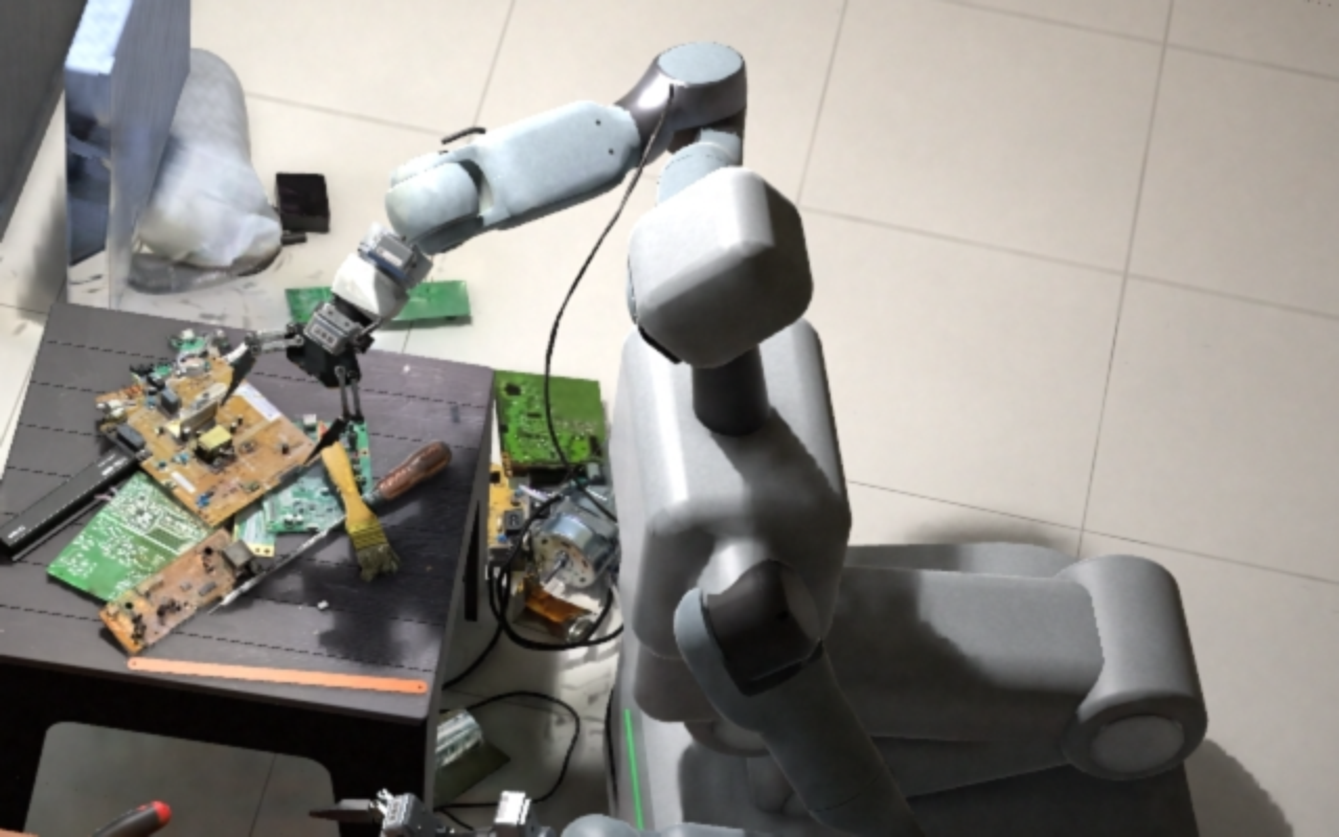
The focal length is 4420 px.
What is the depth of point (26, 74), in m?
5.43
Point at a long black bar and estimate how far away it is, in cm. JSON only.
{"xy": [26, 528], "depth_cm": 458.4}
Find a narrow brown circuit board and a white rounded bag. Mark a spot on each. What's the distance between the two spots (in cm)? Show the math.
Narrow brown circuit board: at (183, 591), depth ≈ 456.4 cm
White rounded bag: at (222, 191), depth ≈ 539.6 cm
Difference across the image ≈ 45.7 cm
Depth difference = 539.6 − 456.4 = 83.2 cm
Total distance = √(difference across the image² + depth difference²) = √(45.7² + 83.2²) = 94.9 cm
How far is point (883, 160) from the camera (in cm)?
561.2
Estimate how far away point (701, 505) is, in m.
4.16
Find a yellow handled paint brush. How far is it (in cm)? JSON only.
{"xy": [365, 526], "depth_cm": 462.9}
